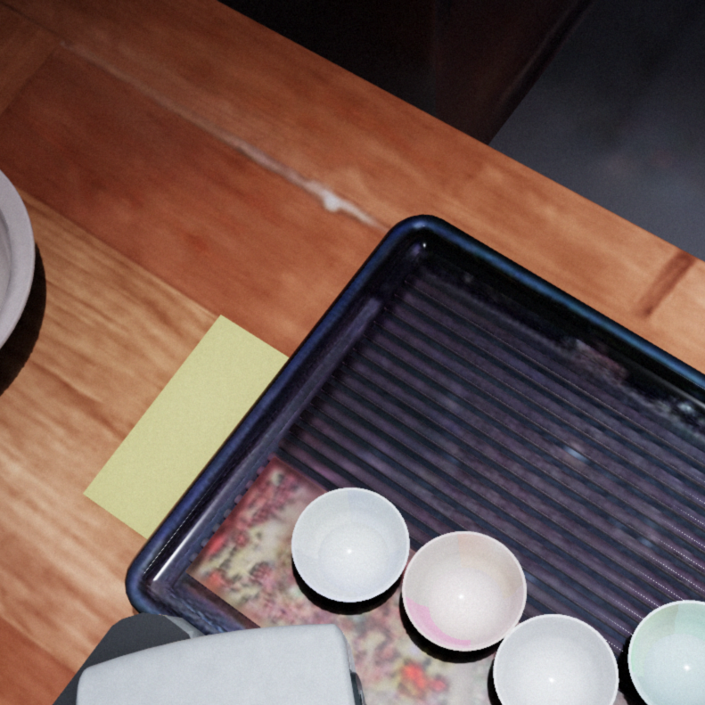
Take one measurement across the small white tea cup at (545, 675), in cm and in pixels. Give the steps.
Physical span ≈ 5.5 cm
Edges: (493, 675), (618, 675)
Span in pixels = 618 - 493 = 125 px
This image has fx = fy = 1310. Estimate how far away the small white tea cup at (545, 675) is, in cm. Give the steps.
Depth = focal length * physical span / span in pixels = 1310 * 5.5 / 125 = 57.6 cm
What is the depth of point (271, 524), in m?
0.67
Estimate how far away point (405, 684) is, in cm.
63.5
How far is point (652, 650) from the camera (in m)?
0.62
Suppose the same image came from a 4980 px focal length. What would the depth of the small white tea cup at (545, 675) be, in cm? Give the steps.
Depth = focal length * physical span / span in pixels = 4980 * 5.5 / 125 = 219.1 cm
